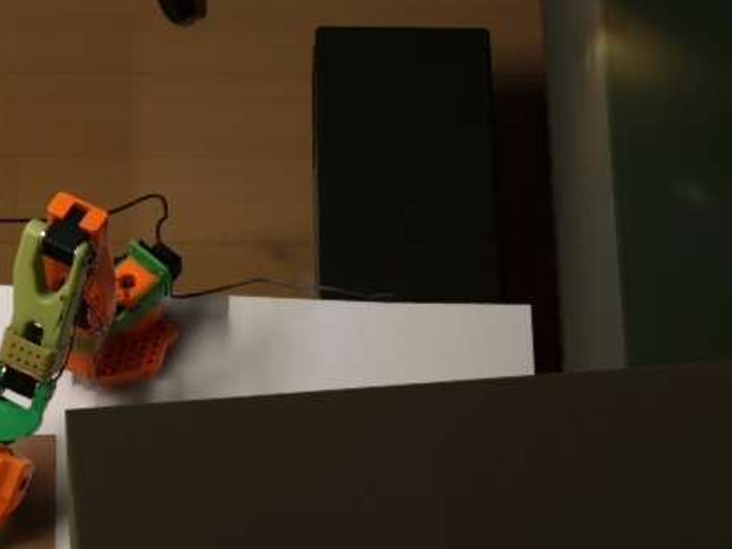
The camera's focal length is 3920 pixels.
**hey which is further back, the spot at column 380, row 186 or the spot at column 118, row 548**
The spot at column 380, row 186

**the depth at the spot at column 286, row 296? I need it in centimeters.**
453 centimetres

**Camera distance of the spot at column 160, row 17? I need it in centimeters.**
475 centimetres

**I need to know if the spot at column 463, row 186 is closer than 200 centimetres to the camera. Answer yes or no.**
No

